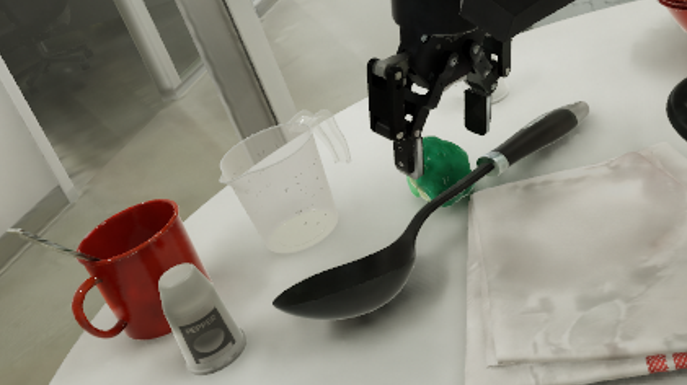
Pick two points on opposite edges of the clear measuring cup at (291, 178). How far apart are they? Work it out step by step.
Real size ≈ 11.1 cm
Endpoints: (266, 128), (322, 239)
Size in the image = √((322 − 266)² + (239 − 128)²) = 124 px
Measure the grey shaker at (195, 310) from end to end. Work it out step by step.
Real size ≈ 7.8 cm
Endpoints: (174, 267), (224, 368)
Size in the image = √((224 − 174)² + (368 − 267)²) = 113 px
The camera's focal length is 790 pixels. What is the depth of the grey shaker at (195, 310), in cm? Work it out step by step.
Distance = focal length × real size / size in the image = 790 × 7.8 / 113 = 54.5 cm
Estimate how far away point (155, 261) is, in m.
0.59
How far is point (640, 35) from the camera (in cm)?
80.4
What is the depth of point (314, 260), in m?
0.64
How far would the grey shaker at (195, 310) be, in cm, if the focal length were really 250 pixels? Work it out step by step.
Distance = focal length × real size / size in the image = 250 × 7.8 / 113 = 17.3 cm
